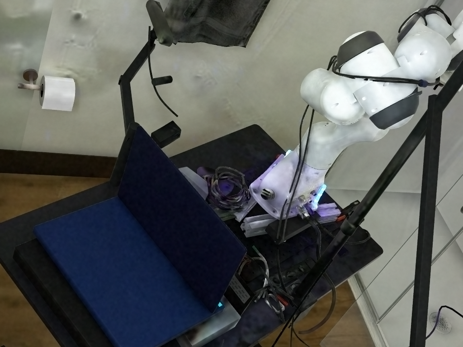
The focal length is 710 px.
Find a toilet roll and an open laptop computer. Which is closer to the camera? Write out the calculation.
Toilet roll: at (58, 99), depth ≈ 243.1 cm
Open laptop computer: at (146, 241), depth ≈ 175.1 cm
Comparison: 175.1 < 243.1
Closer: open laptop computer
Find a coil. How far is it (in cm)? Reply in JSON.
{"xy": [213, 201], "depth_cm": 192.1}
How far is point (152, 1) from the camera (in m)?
1.99
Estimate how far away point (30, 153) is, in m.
2.75
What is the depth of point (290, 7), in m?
2.54
